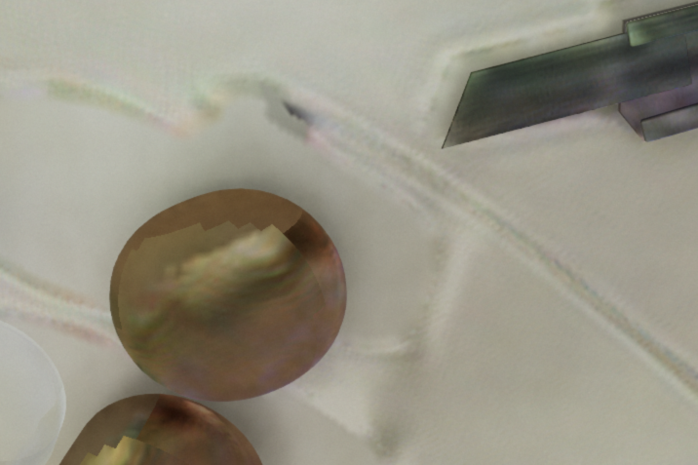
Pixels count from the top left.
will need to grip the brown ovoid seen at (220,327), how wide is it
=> 2.3 inches.
